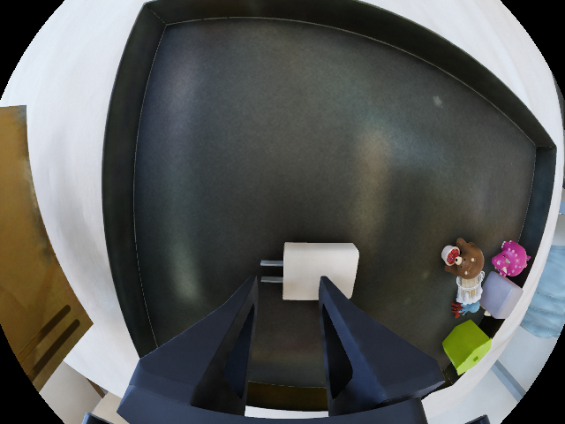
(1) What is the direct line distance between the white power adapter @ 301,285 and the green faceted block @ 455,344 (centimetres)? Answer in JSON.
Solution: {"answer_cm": 20.4}
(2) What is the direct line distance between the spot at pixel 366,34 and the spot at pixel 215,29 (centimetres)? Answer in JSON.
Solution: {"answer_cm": 10.0}
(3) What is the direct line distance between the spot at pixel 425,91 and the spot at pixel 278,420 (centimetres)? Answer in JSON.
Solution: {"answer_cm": 17.5}
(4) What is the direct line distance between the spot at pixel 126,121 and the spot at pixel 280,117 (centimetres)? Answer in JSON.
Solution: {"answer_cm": 10.1}
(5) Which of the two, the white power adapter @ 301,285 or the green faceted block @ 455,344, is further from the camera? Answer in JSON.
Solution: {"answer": "green faceted block"}
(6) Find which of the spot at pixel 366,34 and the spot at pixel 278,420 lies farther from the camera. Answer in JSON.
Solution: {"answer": "spot at pixel 366,34"}
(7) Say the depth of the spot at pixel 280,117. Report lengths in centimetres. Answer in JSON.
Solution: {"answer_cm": 11.3}
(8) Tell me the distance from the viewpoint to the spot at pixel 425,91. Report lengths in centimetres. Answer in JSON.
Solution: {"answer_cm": 10.3}
